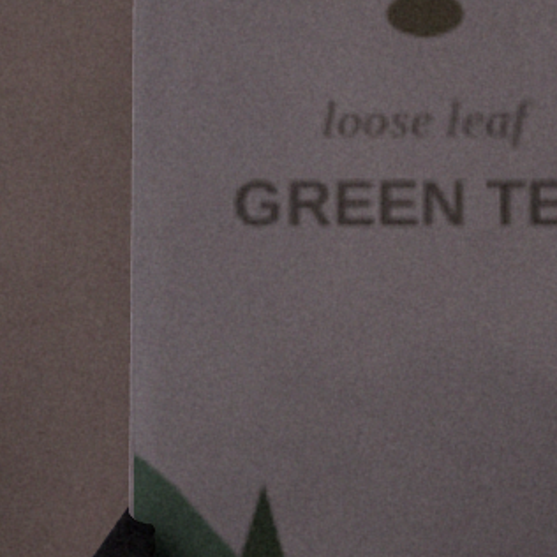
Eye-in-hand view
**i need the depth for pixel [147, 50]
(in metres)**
0.116

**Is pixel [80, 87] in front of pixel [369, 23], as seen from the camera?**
No.

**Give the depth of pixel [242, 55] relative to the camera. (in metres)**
0.115

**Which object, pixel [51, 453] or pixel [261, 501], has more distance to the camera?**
pixel [51, 453]

